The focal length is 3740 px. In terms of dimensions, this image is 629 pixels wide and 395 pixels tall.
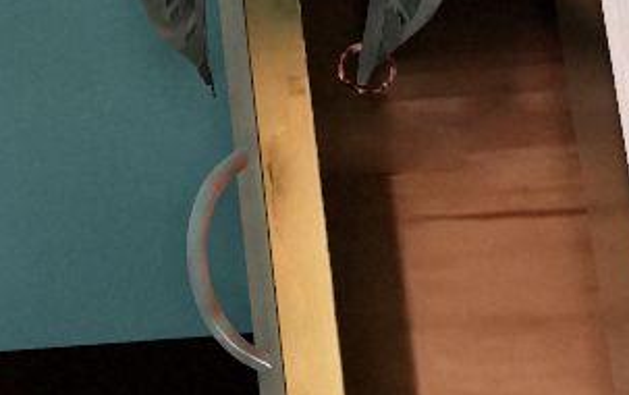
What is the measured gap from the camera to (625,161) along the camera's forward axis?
1.090 metres

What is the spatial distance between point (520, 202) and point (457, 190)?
2.2cm

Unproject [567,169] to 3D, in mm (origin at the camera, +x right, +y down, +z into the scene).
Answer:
(86, -10, 1279)

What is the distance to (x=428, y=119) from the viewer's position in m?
1.287

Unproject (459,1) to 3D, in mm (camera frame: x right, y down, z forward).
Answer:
(51, -69, 1312)

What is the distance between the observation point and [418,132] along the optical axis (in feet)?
4.215

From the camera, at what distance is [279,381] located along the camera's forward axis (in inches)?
45.21

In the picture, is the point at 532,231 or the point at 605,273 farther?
the point at 532,231

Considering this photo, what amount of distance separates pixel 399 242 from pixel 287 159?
0.107 m

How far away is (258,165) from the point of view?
1.174 metres

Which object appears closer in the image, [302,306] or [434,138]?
[302,306]

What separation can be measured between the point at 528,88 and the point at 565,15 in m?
0.109

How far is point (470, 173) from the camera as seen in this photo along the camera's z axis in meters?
1.277

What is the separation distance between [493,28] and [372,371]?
142 millimetres

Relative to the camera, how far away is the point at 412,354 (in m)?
1.241

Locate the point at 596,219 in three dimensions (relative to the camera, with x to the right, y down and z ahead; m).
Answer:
(0.087, 0.007, 1.152)

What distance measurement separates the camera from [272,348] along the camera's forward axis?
3.825 ft

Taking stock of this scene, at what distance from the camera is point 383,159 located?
4.195 ft

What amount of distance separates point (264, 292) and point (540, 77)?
16.2 centimetres

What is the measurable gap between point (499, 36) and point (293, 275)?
7.56 inches

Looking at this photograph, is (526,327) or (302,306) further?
(526,327)
